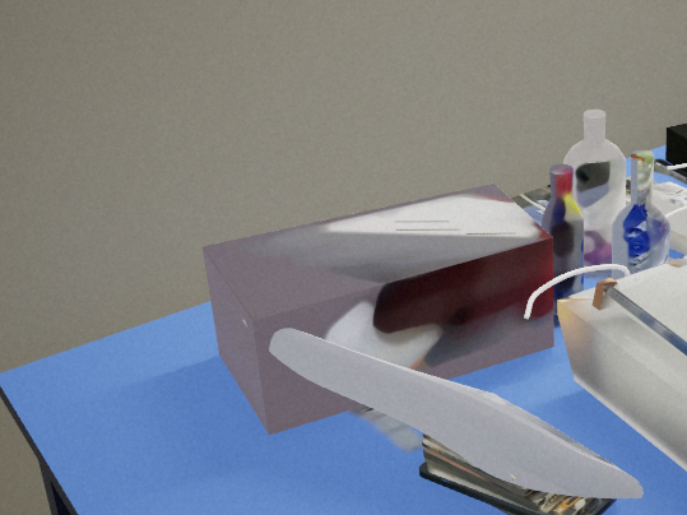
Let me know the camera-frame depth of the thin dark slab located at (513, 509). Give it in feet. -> 4.2
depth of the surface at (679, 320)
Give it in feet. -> 4.3
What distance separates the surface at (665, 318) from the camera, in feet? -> 4.3
